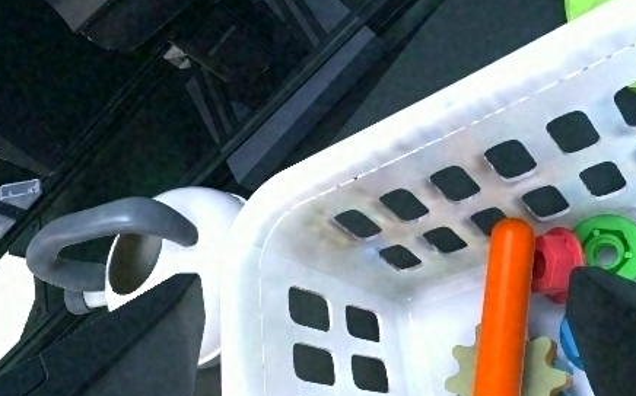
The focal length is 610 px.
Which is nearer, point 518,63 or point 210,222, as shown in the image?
point 518,63

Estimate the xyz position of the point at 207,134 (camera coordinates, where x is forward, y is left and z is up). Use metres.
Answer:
(0.513, 0.092, 0.053)

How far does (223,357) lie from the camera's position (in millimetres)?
244

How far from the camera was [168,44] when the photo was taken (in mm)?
578

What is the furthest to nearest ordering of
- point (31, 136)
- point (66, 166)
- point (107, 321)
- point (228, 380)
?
point (66, 166), point (228, 380), point (31, 136), point (107, 321)

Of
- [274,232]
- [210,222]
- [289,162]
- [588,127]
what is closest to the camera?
[274,232]

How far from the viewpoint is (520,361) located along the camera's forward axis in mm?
247

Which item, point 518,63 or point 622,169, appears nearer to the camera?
point 518,63

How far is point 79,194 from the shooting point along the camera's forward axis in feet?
2.016

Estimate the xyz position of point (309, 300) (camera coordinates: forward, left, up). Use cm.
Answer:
(37.7, 0.5, -6.4)

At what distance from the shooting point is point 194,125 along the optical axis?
53.0 centimetres

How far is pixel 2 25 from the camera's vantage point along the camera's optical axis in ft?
1.735

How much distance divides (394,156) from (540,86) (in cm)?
6.0

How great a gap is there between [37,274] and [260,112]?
0.185 metres

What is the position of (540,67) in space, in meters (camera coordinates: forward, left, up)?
(0.205, -0.075, 0.044)

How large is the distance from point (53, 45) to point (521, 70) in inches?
18.83

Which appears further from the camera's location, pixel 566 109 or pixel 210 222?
pixel 210 222

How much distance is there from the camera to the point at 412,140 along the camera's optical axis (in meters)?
0.233

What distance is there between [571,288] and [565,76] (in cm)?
12.3

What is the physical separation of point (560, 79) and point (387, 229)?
0.105m

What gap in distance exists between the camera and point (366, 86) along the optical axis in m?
0.416

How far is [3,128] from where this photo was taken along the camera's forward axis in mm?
189
